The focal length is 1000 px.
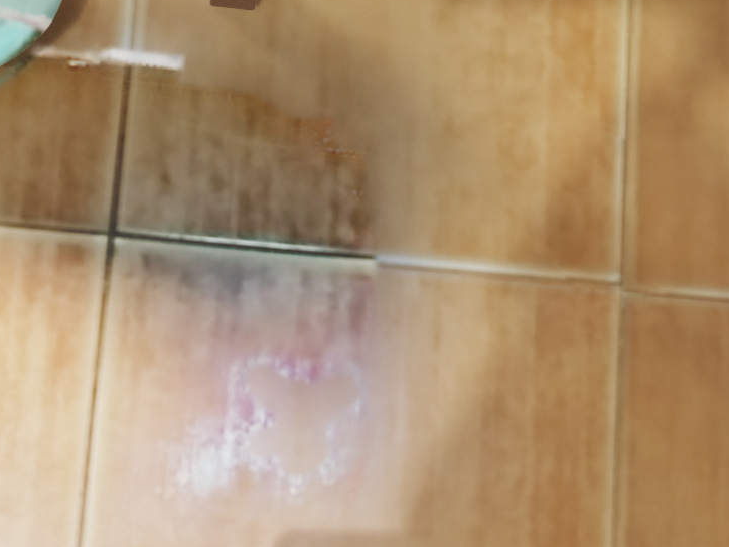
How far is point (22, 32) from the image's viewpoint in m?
0.84

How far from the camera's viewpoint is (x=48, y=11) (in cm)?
84.4

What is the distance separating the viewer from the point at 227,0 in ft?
3.02

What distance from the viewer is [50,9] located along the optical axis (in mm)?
845

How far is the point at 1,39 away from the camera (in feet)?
2.72
